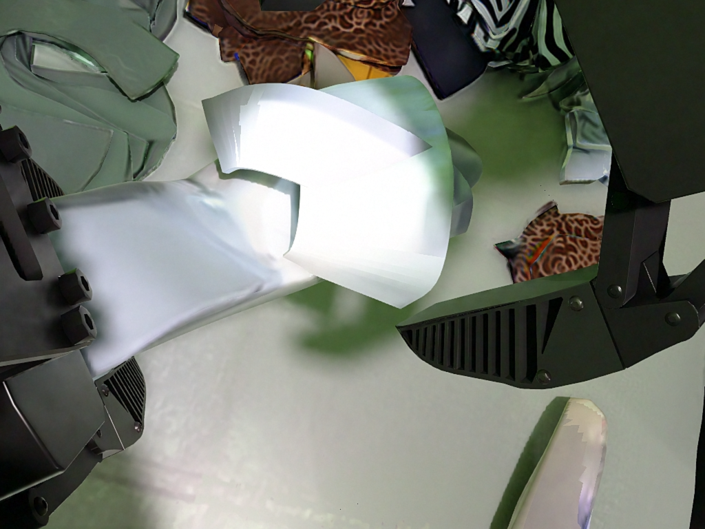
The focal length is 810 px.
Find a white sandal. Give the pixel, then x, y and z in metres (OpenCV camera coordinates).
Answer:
(363, 209), at (0.004, -0.020, 0.295)

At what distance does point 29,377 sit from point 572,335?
0.121m

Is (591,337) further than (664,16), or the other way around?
(591,337)

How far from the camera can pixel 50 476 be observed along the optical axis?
0.511 feet

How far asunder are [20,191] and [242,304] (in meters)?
0.172

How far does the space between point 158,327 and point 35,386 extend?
78 mm

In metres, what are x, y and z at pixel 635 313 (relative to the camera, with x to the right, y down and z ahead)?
(0.064, 0.011, 0.183)

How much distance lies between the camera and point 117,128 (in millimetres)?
570

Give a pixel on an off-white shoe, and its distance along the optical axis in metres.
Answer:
(582, 455), 0.518 metres

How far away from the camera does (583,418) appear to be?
540 millimetres

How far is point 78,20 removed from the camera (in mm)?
569

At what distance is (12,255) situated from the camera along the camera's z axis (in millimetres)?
122

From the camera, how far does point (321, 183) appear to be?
0.970 ft

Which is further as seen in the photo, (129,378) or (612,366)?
(129,378)

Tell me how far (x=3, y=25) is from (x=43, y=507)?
47.3cm

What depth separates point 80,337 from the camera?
11.8 cm

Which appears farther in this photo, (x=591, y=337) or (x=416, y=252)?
(x=416, y=252)

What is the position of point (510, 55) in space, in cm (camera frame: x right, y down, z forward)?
(12.5, -16.6, 64.2)

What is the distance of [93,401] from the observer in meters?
0.187
